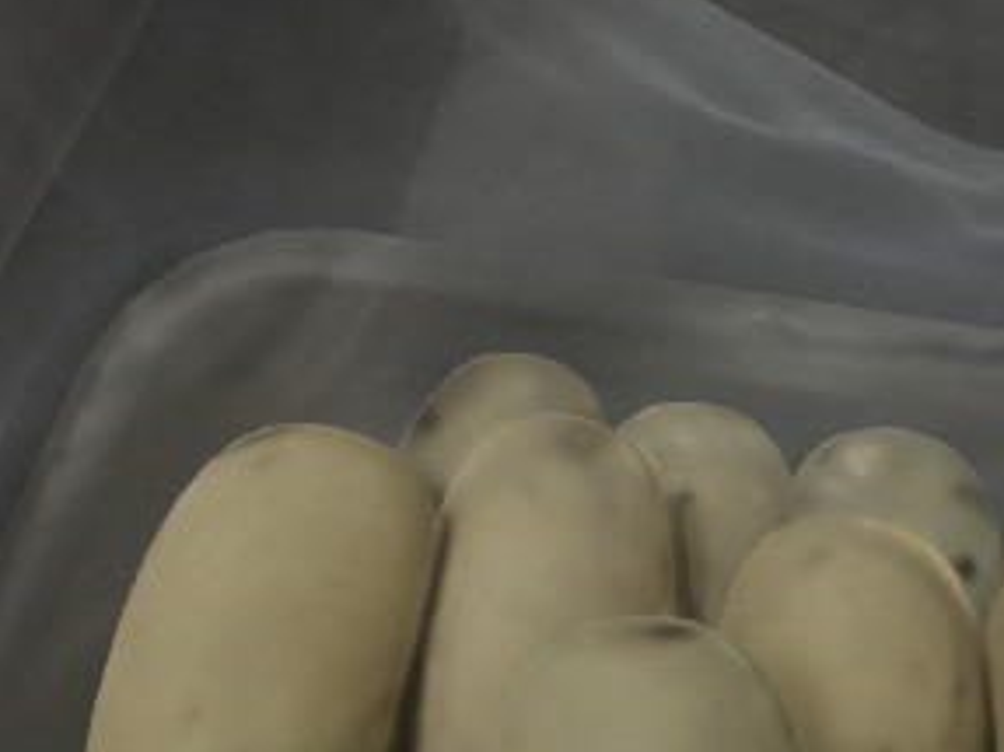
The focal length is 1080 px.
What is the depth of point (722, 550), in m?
0.141
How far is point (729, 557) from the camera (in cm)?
14.1
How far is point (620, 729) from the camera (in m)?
0.087
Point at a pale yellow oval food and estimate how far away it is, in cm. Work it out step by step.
Location: (257, 694)
Opposite edges: (126, 607), (405, 674)
Span in the image = √((405 - 126)² + (674 - 607)²) = 287 px
Actual span ≈ 3.1 cm
Distance from the camera = focal length · actual span / span in the image = 1080 · 3.1 / 287 = 11.7 cm
